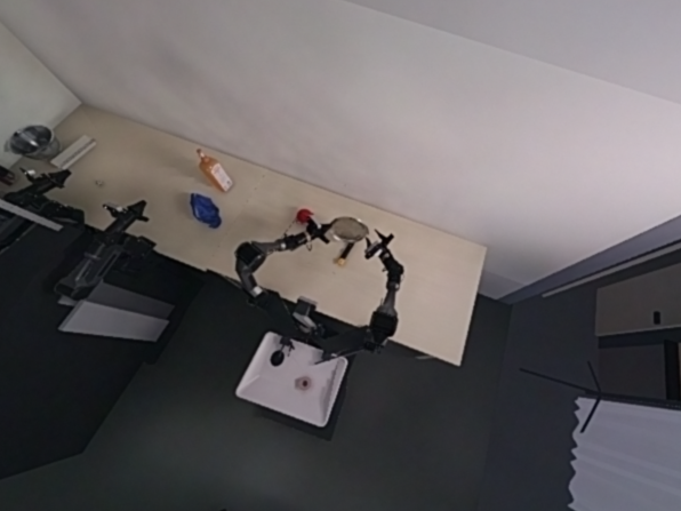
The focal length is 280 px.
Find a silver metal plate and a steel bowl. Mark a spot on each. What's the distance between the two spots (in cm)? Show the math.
Silver metal plate: at (354, 228), depth ≈ 146.0 cm
Steel bowl: at (49, 144), depth ≈ 157.0 cm
Difference across the image ≈ 179.0 cm
Depth difference = 157.0 − 146.0 = 11.0 cm
Distance = √(difference across the image² + depth difference²) = √(179.0² + 11.0²) = 179.3 cm
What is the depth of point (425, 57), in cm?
83.3
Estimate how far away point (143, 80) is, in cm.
139.4
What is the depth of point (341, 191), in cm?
166.6
